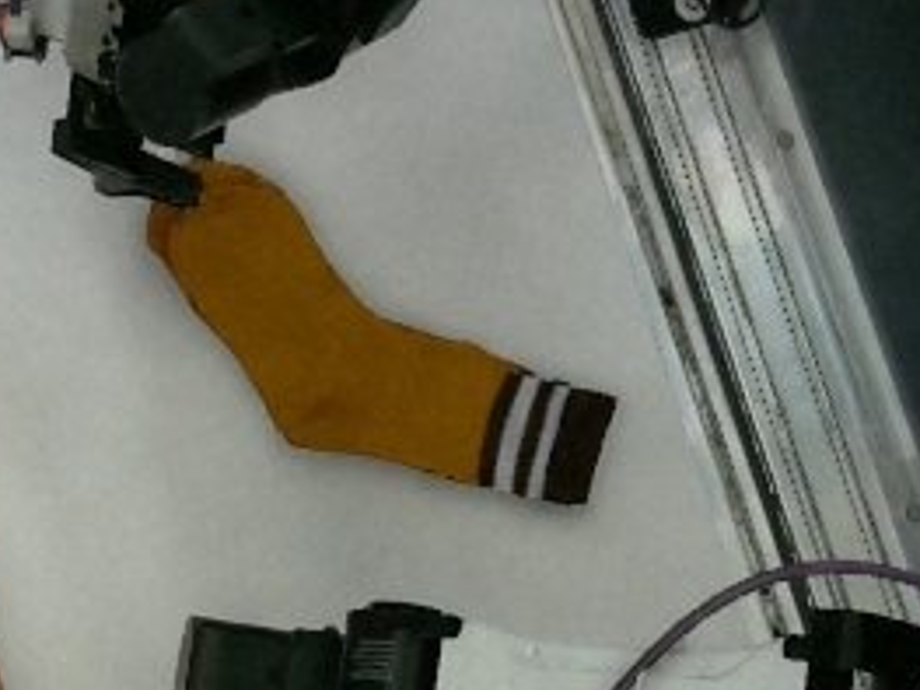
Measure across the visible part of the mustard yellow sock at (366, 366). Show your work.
Real size ~ 31.0 cm
Endpoints: (147, 229), (585, 503)
Apparent size = sqrt((585 - 147)**2 + (503 - 229)**2) = 517 px
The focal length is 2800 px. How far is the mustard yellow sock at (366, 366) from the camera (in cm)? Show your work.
Depth = focal length * real size / apparent size = 2800 * 31.0 / 517 = 167.9 cm
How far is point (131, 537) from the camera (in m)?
1.676
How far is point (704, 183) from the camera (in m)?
1.711
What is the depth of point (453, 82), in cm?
172.6
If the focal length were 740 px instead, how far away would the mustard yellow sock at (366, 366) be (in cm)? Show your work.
Depth = focal length * real size / apparent size = 740 * 31.0 / 517 = 44.4 cm
